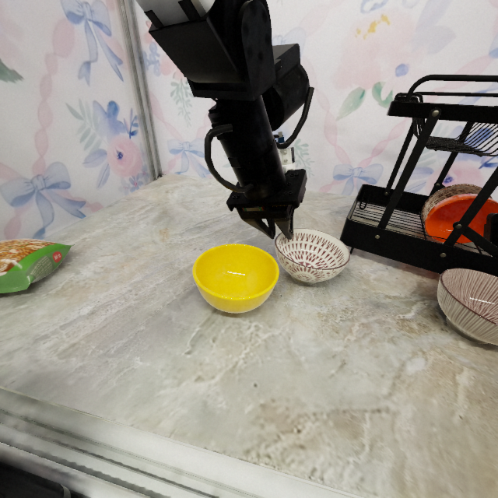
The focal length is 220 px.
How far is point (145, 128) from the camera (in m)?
0.73
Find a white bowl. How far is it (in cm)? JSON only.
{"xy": [322, 250], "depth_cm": 38.4}
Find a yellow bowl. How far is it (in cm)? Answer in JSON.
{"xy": [222, 287], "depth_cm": 32.4}
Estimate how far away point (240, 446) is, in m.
0.19
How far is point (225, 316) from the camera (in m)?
0.29
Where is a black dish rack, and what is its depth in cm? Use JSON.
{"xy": [415, 257], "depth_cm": 36.6}
